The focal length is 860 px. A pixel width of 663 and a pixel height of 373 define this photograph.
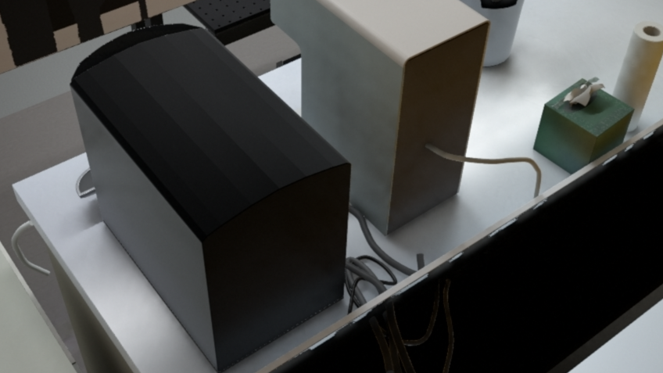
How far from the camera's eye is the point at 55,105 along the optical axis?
2953 millimetres

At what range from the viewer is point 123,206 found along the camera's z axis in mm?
1305

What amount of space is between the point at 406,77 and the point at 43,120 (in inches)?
78.66

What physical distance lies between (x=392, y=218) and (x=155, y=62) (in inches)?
18.47

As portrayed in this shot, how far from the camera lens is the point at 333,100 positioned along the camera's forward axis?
140.4 centimetres

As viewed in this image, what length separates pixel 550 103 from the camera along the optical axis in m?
1.550

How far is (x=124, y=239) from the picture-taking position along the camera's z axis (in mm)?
1397

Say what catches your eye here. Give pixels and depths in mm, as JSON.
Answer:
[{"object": "green tissue box", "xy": [582, 112], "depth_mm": 1534}, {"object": "black coffee machine", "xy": [202, 235], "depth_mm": 1057}, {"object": "white paper towel roll", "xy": [635, 90], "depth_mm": 1594}]

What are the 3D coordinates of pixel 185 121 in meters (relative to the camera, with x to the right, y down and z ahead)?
(-0.200, -0.089, 1.176)

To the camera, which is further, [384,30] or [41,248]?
[41,248]

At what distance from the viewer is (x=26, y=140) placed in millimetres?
2832

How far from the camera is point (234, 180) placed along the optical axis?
110.2 centimetres

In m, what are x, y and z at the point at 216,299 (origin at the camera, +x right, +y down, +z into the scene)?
(-0.153, 0.151, 1.152)

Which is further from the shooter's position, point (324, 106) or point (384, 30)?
point (324, 106)

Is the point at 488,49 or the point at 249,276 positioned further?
the point at 488,49

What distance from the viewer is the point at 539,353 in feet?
6.582

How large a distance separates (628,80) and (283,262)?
79.3 cm

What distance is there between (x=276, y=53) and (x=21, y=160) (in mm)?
985
